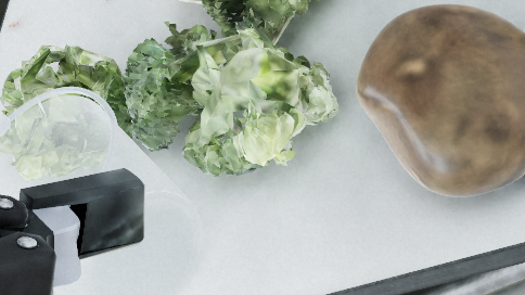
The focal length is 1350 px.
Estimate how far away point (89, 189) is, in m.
0.350
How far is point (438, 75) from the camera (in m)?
0.408
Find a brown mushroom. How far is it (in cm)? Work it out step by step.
Position in the image: (453, 106)
Edges: (440, 4), (440, 194)
Span in the image = 194 - 4 = 190 px
Actual span ≈ 5.9 cm
Depth = focal length * actual span / span in the image = 1350 * 5.9 / 190 = 41.9 cm
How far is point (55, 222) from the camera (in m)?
0.337
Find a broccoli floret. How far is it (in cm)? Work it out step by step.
Position in the image: (273, 99)
Edges: (209, 173), (286, 47)
Span in the image = sqrt((286 - 209)^2 + (173 - 47)^2) = 148 px
Actual span ≈ 5.6 cm
Depth = focal length * actual span / span in the image = 1350 * 5.6 / 148 = 51.1 cm
